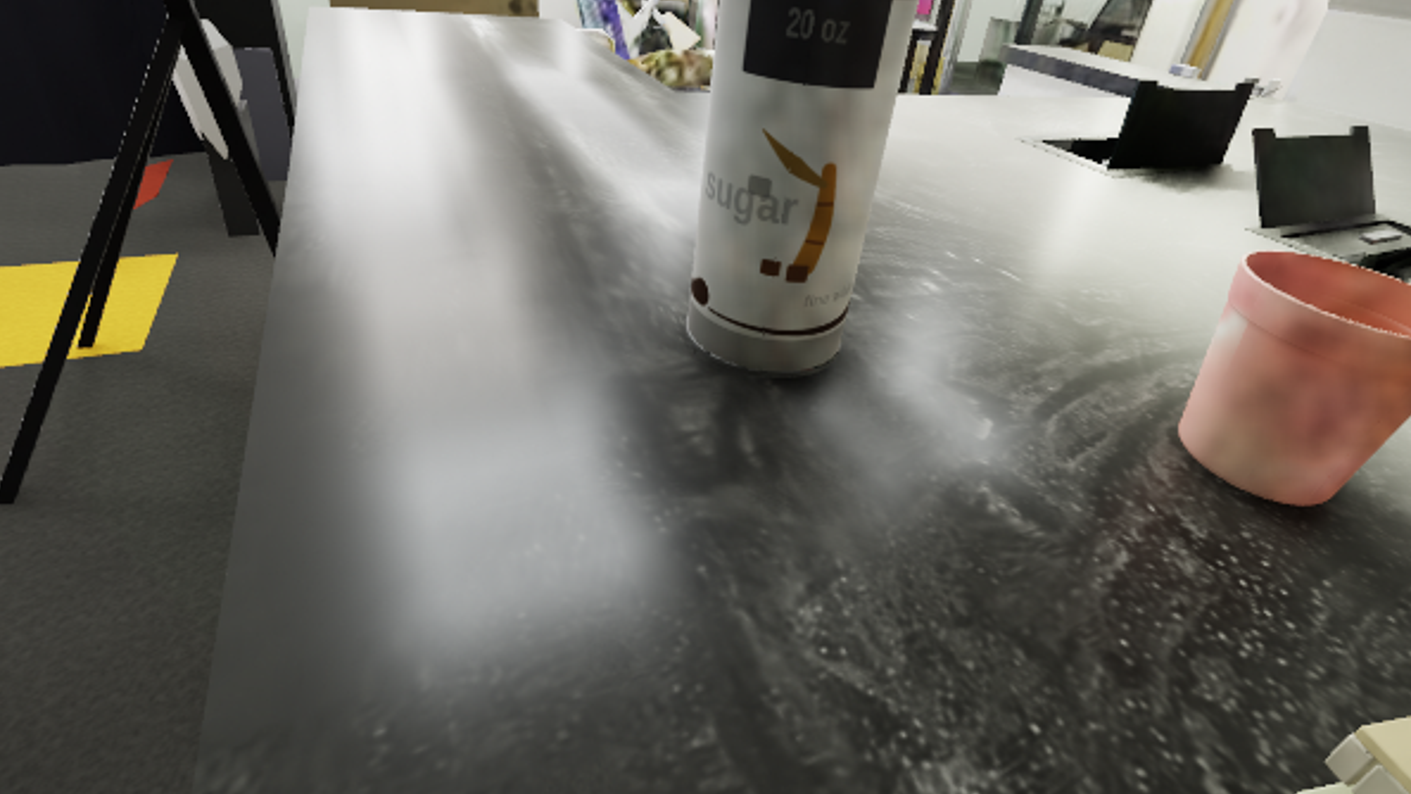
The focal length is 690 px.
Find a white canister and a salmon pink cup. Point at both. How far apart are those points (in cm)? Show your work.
White canister: at (813, 53), depth ~ 24.5 cm
Salmon pink cup: at (1312, 383), depth ~ 24.9 cm
Offset across the image ~ 21.5 cm
Depth offset = 24.9 - 24.5 = 0.4 cm
Total distance = sqrt(offset across the image**2 + depth offset**2) = sqrt(21.5**2 + 0.4**2) = 21.5 cm
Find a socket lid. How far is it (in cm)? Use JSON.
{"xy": [1167, 136], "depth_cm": 72.9}
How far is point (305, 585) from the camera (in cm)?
19.7
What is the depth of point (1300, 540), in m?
0.260
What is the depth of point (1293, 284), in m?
0.297
